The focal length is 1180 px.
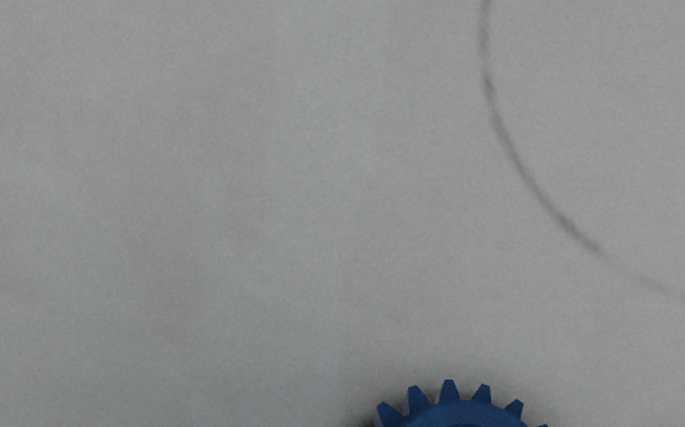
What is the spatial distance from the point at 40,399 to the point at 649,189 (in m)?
0.068

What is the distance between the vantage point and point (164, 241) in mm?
125

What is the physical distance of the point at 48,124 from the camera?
0.425 feet

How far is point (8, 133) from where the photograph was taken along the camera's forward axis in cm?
12.9

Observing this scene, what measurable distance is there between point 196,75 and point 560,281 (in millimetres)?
46

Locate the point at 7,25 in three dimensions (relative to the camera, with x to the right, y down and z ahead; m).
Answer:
(-0.038, -0.021, 0.133)

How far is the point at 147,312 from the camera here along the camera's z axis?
0.123m

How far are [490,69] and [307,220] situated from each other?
0.027 meters

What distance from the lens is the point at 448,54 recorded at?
0.433ft

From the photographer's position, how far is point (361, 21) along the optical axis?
0.133m

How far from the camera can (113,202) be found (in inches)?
4.99

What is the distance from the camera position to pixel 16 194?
0.417 feet

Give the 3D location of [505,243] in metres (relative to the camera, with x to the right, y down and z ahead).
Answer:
(0.017, 0.003, 0.125)

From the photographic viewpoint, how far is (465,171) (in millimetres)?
128

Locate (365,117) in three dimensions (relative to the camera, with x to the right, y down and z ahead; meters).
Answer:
(0.003, -0.011, 0.130)

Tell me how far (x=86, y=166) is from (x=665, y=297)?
6.3 cm

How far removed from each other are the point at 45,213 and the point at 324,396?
36 millimetres

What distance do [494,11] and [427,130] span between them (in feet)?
0.054
